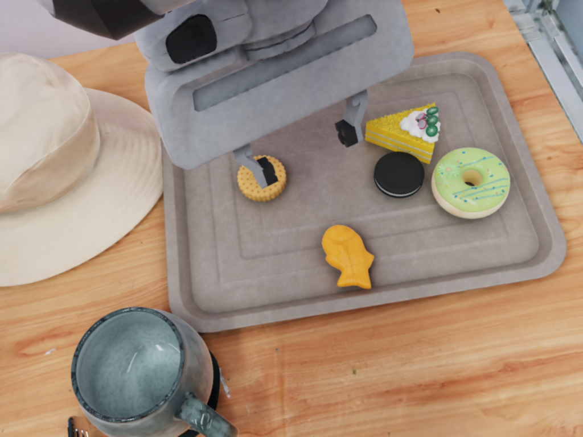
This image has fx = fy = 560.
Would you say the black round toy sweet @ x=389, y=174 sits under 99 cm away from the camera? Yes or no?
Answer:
Yes.
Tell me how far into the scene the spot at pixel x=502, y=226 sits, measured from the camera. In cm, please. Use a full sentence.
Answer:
The image puts the spot at pixel x=502, y=226 at a depth of 50.5 cm.
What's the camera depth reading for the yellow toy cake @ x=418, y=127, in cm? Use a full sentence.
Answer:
The estimated depth of the yellow toy cake @ x=418, y=127 from the camera is 51.9 cm.
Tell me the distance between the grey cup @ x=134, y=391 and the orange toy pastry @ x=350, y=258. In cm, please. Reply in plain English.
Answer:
Straight-line distance, the grey cup @ x=134, y=391 to the orange toy pastry @ x=350, y=258: 21.2 cm.
